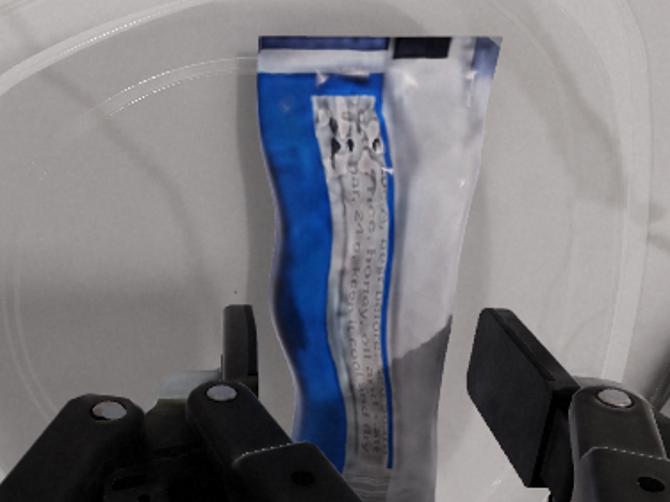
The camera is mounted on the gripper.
the point at 296,472 depth (from camera):
0.092 metres
the point at 622,417 depth (from camera):
0.123 metres
the point at 89,495 observed depth:
0.095 metres
estimated 3D distance, the point at 622,417 to the point at 496,390:
0.037 metres
3D dist the point at 302,54 to the point at 89,495:
0.106 metres
depth of the point at 417,353:
0.176 metres
the point at 417,353 / the point at 296,472 distance:
0.087 metres
viewer distance to the point at 496,390:
0.159 metres
